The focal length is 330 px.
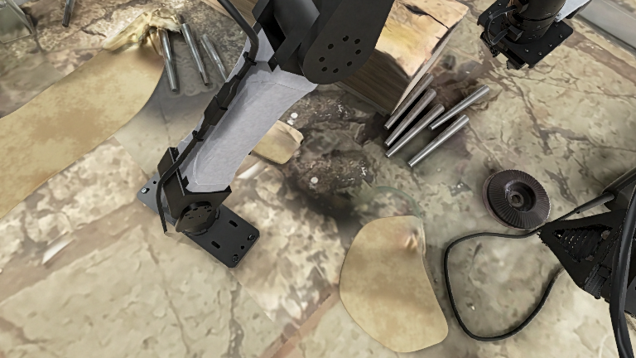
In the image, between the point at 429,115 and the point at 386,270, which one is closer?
the point at 386,270

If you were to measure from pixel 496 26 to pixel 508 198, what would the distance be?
277 millimetres

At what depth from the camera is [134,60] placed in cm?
65.2

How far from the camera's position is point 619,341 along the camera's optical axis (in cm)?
16.7

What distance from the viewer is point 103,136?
1.919 ft

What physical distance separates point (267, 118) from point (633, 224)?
28.0cm

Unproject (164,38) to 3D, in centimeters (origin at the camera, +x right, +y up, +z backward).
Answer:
(-30.4, 27.8, -65.9)

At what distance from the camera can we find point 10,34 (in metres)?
0.65

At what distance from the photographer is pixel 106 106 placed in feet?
2.00

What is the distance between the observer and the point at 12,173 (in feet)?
1.81

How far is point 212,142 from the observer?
33.8 centimetres

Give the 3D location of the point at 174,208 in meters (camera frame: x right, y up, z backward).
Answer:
(-0.167, -0.034, -0.388)

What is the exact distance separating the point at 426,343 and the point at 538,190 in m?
0.32

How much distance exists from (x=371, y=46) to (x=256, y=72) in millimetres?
98

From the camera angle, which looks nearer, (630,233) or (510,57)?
(630,233)

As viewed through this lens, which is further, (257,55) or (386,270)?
(386,270)

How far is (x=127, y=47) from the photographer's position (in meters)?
0.66

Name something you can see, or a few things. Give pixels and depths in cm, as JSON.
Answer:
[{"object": "flat tan slab", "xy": [132, 61], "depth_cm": 65.1}, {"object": "power cord", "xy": [561, 268], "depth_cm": 52.7}, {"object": "flat beige sheet", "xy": [383, 295], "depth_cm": 50.2}, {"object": "tapered metal rod", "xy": [446, 117], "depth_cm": 62.2}, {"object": "dark flap disc", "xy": [512, 181], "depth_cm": 56.6}]
